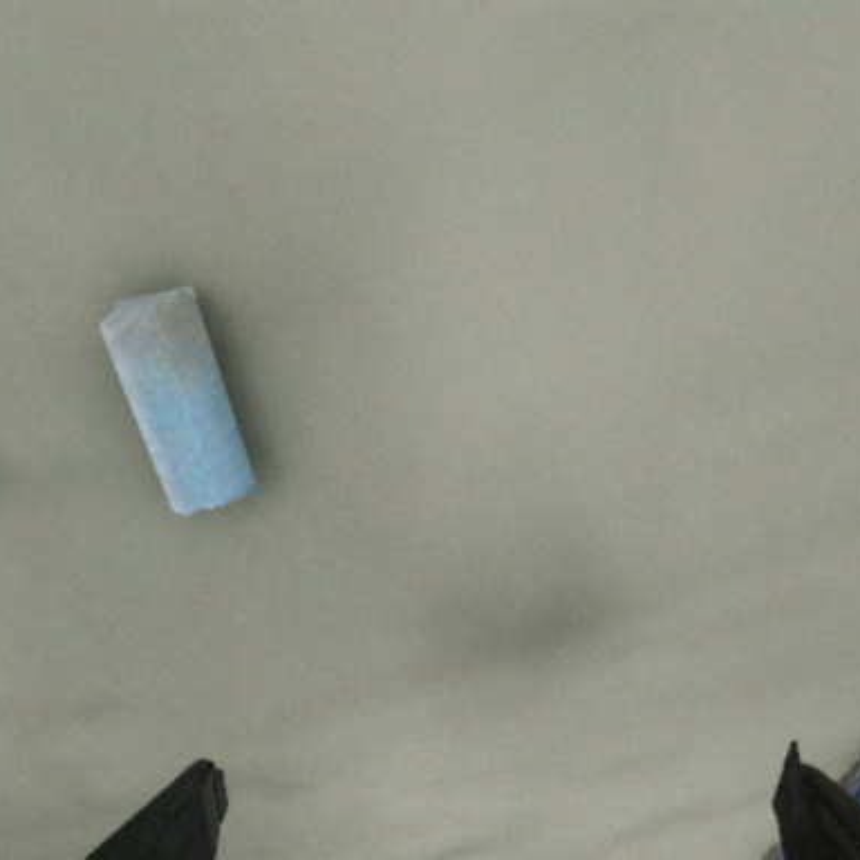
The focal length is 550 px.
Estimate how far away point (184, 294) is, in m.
0.112
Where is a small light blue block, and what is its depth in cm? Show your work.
Position in the image: (207, 431)
Endpoints: (141, 295), (212, 508)
Size in pixels = sqrt((212 - 141)^2 + (508 - 295)^2) = 225 px
True size: about 4.6 cm
Distance from the camera = focal length * true size / size in pixels = 550 * 4.6 / 225 = 11.2 cm
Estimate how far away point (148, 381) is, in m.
0.108
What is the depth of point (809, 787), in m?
0.083
